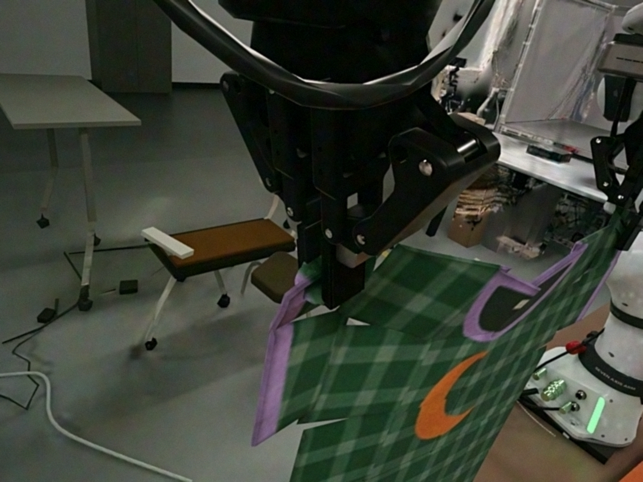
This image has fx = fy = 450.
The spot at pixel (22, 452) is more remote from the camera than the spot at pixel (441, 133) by 129 cm.
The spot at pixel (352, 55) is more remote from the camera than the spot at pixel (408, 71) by 3 cm.
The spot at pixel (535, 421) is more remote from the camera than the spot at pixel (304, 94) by 78 cm.
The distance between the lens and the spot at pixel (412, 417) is 37 cm.
